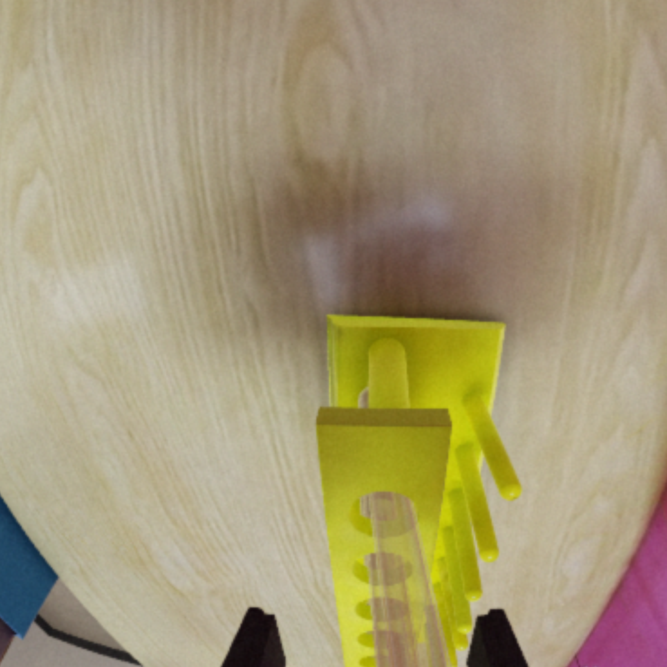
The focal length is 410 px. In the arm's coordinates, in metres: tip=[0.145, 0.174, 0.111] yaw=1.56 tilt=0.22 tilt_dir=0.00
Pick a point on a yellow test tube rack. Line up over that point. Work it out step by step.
Yellow test tube rack: at (440, 413)
Going straight down, the gripper lands at: (376, 559)
Gap right in the picture ≈ 0.020 m
Gap up in the picture ≈ 0.041 m
Picture right, in the arm's axes = (cos(yaw), sin(yaw)) = (cos(1.56), sin(1.56)) = (0.011, 1.000)
Picture up, in the arm's axes = (-sin(yaw), cos(yaw)) = (-1.000, 0.011)
Move = gap right × picture right + gap up × picture up = 0.020 × (0.011, 1.000) + 0.041 × (-1.000, 0.011) = (-0.041, 0.020) m
Goal = tip + move = (0.145, 0.174) + (-0.041, 0.020) = (0.104, 0.194) m
Length of the move = √((-0.041)² + 0.020²) = 0.046 m
Lined up already (within 0.02 m)? 0.046 ≥ 0.02, so no
